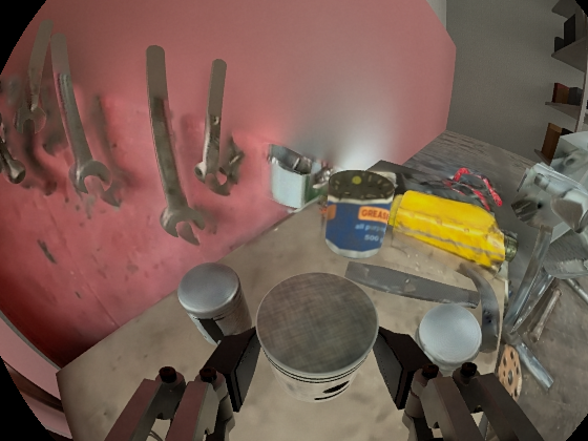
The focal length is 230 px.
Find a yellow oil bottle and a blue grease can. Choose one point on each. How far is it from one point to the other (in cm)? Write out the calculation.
Yellow oil bottle: at (425, 230), depth ≈ 31.4 cm
Blue grease can: at (356, 233), depth ≈ 28.6 cm
Difference in the image plane ≈ 11.1 cm
Depth difference = 31.4 - 28.6 = 2.8 cm
Total distance = sqrt(difference in the image plane^2 + depth difference^2) = sqrt(11.1^2 + 2.8^2) = 11.4 cm
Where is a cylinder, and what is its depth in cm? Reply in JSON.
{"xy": [328, 322], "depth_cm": 9.2}
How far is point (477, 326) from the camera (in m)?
0.144
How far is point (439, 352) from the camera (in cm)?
13.2
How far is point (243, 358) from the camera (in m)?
0.074
